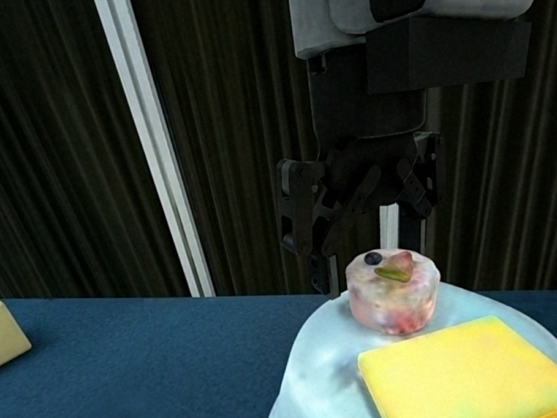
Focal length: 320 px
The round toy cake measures 6.3 cm across.
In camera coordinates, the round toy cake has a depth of 22.3 cm.
